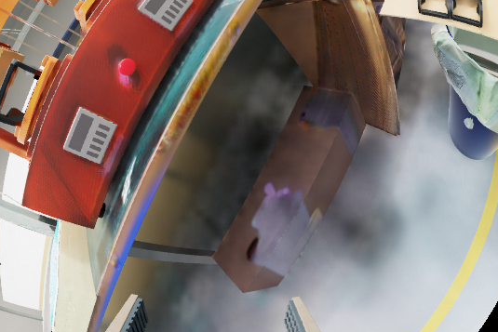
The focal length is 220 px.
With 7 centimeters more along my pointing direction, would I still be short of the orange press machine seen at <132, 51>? Yes.
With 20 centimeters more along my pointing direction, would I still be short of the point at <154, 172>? No.
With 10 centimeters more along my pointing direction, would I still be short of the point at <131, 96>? Yes.
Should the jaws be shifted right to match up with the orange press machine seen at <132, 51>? No.
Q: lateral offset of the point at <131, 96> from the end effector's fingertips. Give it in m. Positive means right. -0.105
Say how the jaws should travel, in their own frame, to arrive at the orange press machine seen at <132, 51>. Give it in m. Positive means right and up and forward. [-0.102, 0.195, 0.131]
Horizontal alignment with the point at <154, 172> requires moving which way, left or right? left
